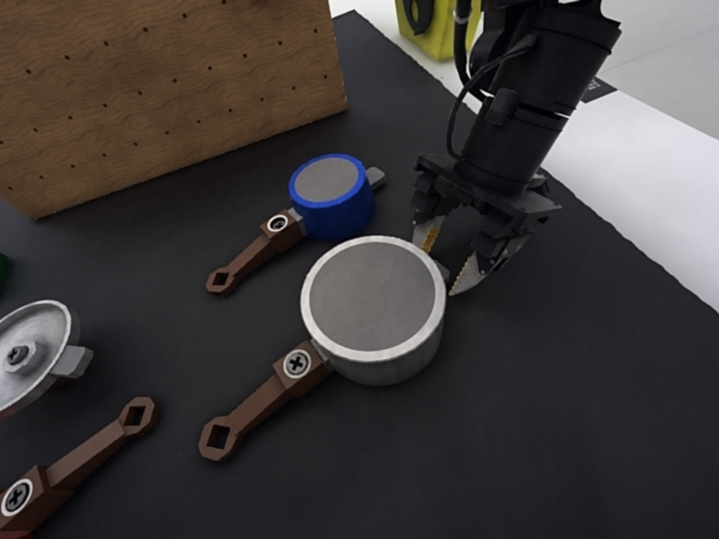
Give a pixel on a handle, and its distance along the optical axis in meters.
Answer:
(263, 405), 0.268 meters

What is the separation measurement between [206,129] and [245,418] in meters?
0.426

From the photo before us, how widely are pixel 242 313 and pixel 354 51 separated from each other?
0.584 metres

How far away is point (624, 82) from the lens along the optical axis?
5.389 feet

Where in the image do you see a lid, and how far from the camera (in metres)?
(46, 321), 0.325 metres

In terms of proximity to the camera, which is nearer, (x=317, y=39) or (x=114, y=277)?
(x=114, y=277)

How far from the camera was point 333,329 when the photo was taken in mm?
256

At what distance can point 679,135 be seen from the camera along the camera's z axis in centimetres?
42.8

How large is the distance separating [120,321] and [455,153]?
1.294ft

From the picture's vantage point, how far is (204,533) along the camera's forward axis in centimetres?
24.1

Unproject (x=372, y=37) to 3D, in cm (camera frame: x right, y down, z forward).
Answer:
(2.1, -47.4, 68.4)

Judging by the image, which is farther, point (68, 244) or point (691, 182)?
point (68, 244)

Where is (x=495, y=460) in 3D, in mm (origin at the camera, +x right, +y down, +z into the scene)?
(96, 138, 247)

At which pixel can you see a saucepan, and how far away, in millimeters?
(381, 310), 259 millimeters

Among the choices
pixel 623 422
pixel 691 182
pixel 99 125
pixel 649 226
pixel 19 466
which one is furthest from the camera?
pixel 99 125

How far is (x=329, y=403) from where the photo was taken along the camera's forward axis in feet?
0.931

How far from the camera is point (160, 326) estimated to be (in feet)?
1.157

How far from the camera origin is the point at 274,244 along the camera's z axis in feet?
1.206

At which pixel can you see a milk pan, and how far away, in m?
[324,204], 0.351 m

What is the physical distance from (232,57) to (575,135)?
46.2 cm

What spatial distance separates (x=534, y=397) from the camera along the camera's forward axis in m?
0.268
